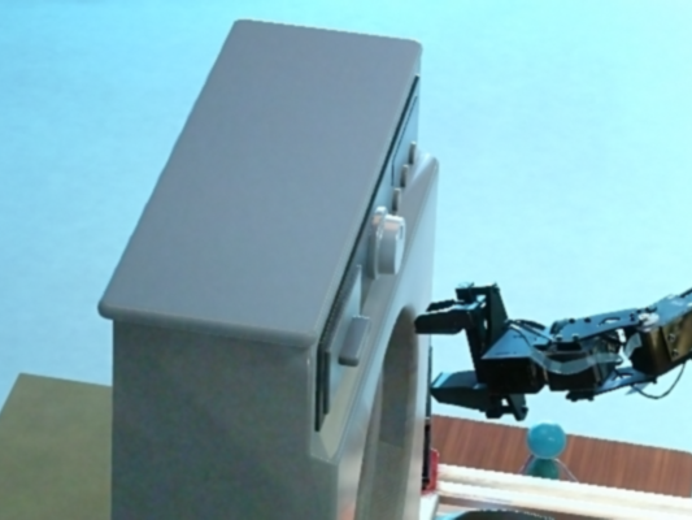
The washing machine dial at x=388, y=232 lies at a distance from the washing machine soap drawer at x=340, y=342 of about 0.4 feet.
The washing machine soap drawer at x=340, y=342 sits 6.3 feet from the camera.
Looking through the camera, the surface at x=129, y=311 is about 6.1 feet away.
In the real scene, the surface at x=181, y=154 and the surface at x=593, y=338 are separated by 1.0 feet, point to point.
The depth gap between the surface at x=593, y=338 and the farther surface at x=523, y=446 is 1.9 feet.
